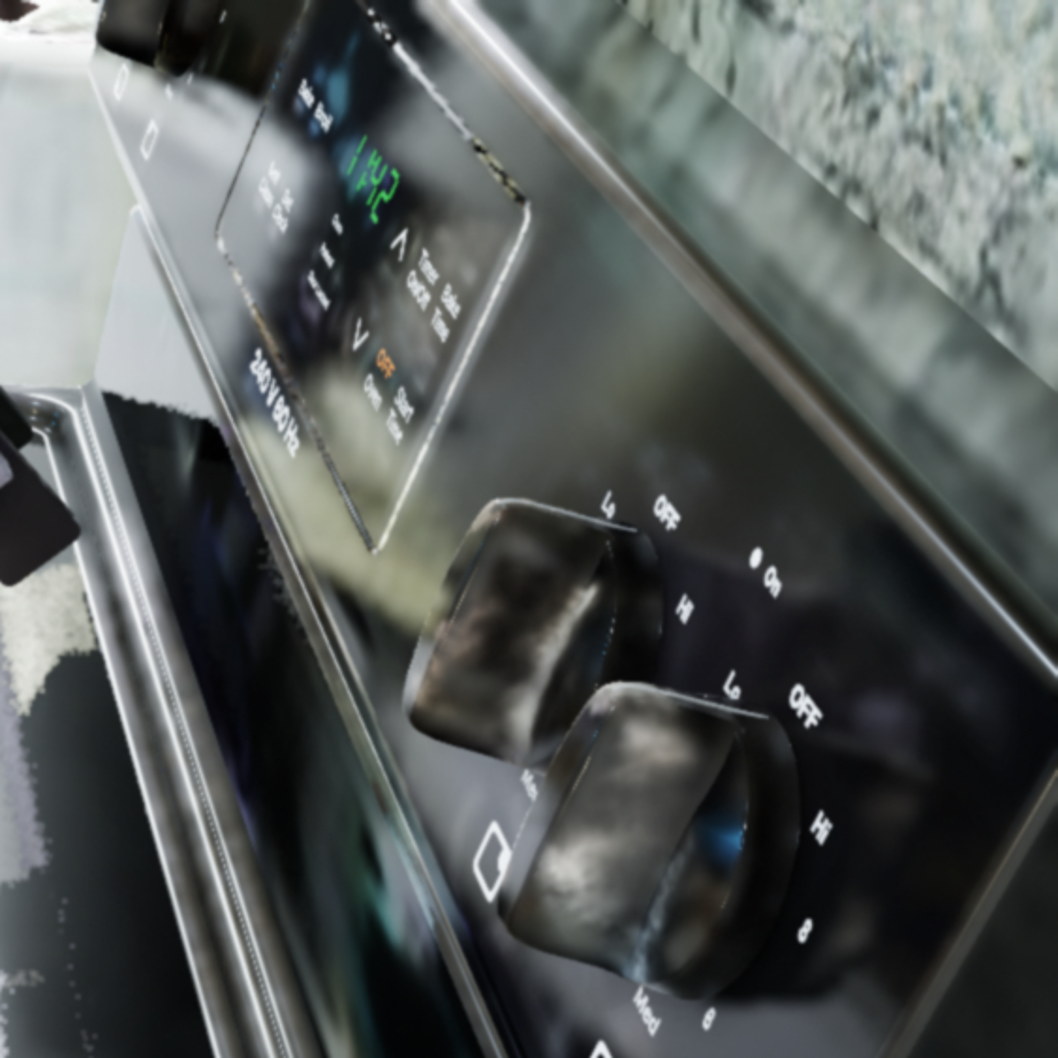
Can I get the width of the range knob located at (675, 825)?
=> 4.5 centimetres
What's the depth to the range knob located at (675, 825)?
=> 44.2 centimetres
